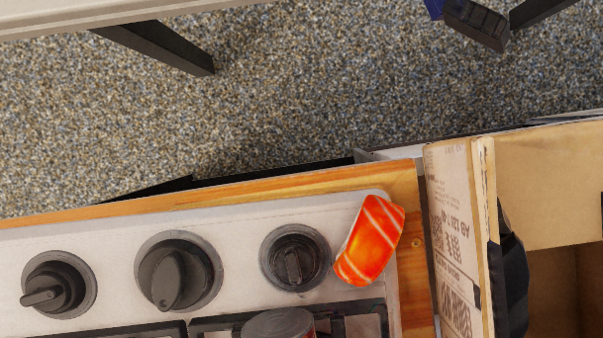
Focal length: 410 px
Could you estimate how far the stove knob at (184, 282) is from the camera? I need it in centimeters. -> 26.7 cm
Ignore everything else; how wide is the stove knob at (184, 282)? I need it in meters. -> 0.048 m
